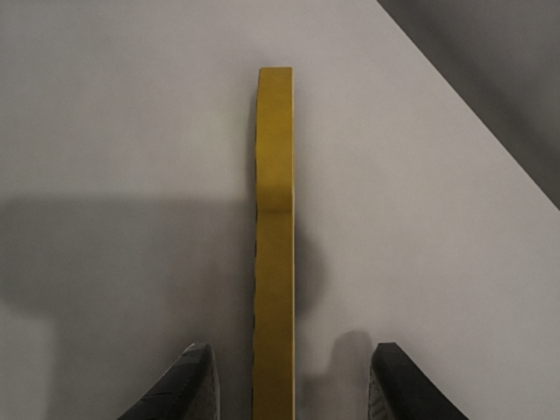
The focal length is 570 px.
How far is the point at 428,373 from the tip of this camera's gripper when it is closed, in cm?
3.4

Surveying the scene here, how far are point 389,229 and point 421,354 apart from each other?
0.103 ft

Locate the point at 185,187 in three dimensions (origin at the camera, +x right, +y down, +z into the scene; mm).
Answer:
(-25, -6, 150)

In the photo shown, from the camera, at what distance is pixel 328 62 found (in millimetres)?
164

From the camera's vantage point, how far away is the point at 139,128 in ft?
0.518

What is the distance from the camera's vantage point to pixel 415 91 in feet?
0.521

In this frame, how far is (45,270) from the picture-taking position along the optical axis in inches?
5.63

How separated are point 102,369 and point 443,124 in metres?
0.107

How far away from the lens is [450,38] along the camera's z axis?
226 mm

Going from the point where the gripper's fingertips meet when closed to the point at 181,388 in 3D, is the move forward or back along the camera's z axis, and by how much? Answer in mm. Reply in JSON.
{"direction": "back", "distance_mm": 23}

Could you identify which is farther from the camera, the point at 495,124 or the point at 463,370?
the point at 495,124

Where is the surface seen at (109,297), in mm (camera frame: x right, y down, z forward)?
(-42, 21, 140)

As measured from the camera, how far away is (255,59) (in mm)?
165

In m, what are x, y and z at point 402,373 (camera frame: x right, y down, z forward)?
(0.021, 0.028, 0.097)

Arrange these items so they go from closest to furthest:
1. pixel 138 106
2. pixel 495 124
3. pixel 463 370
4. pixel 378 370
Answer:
pixel 378 370 → pixel 463 370 → pixel 138 106 → pixel 495 124

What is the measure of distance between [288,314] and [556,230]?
0.243ft

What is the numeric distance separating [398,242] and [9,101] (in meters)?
0.116

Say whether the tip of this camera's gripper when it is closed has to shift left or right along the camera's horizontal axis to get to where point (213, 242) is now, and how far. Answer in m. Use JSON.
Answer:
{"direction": "left", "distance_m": 0.020}

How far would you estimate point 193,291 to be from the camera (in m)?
0.139

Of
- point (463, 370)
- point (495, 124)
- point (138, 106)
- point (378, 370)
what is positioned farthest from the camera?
point (495, 124)

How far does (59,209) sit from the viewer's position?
0.490 ft

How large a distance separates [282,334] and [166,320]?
36mm

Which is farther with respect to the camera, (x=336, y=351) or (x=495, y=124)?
(x=495, y=124)

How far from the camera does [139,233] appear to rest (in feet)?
0.479

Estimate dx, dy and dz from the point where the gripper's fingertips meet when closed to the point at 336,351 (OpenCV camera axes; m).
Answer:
(0.010, -0.003, 0.017)

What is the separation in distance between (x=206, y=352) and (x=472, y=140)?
0.091 meters

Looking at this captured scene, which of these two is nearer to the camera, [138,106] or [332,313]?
[332,313]
